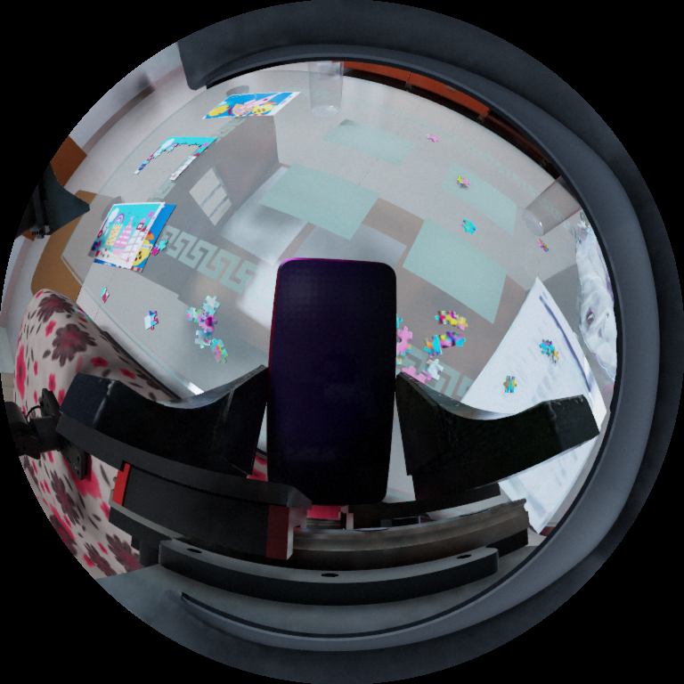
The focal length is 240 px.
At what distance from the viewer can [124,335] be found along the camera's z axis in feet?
2.010

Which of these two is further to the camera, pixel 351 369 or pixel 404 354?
pixel 404 354

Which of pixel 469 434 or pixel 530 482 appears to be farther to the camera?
pixel 530 482

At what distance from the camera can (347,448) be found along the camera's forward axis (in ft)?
0.456

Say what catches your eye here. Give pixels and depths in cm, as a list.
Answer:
- seaside scene picture card [108,243]: 21.3 cm
- blue picture card [259,99]: 26.2 cm
- clear jar [323,76]: 17.5 cm
- black phone [317,310]: 14.8 cm

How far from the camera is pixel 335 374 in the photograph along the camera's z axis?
0.473 ft

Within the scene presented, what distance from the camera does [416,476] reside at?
0.351ft

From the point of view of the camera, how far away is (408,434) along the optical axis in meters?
0.118

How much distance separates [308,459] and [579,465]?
0.432 m

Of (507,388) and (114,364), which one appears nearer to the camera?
(507,388)

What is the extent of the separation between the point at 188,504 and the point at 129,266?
33.9 cm

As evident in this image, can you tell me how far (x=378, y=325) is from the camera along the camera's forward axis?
0.149 m

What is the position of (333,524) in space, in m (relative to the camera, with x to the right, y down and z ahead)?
(-0.004, 0.082, 0.085)

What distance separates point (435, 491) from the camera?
3.26 inches

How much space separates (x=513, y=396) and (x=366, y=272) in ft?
0.708

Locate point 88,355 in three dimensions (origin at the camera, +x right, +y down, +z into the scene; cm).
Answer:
(-49.1, 2.7, 26.7)

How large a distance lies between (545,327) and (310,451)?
0.309m

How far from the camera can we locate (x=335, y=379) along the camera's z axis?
0.144 meters
